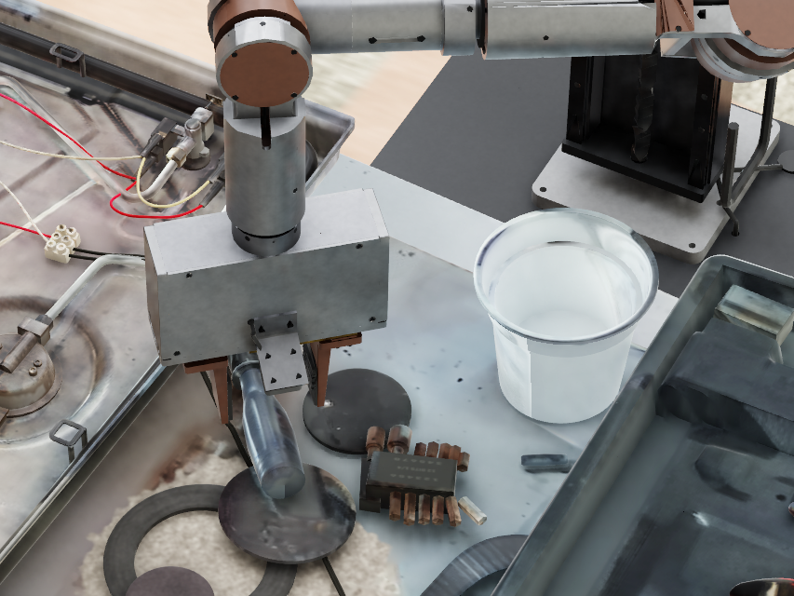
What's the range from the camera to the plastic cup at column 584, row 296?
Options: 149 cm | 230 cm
230 cm
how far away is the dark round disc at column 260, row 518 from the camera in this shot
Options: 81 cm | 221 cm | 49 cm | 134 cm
221 cm
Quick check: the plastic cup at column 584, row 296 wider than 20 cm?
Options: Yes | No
No
